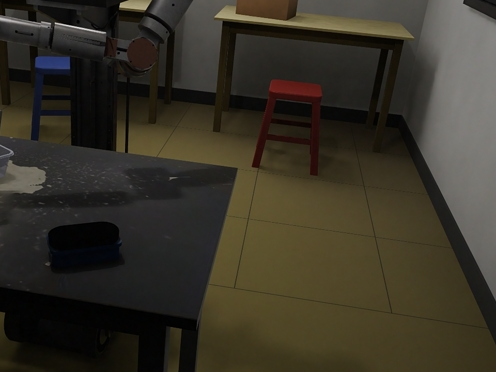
How far is the board eraser at pixel (x=105, y=240) from me, looking through this camera in mm?
Answer:
983
will need to grip the board eraser at pixel (x=105, y=240), how wide is it
Measure in mm.
Answer:
71
I'd like the real length of the board eraser at pixel (x=105, y=240), please. Measure in mm.
Answer:
122
